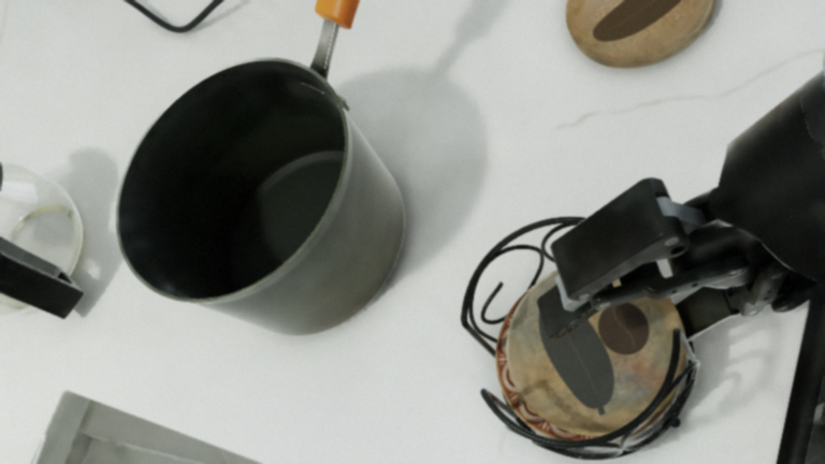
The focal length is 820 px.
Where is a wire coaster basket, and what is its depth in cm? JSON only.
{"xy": [685, 345], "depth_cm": 41.9}
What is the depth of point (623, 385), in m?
0.434
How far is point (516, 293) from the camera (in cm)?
52.2
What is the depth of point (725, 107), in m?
0.513
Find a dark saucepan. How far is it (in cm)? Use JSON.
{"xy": [261, 153], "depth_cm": 61.7}
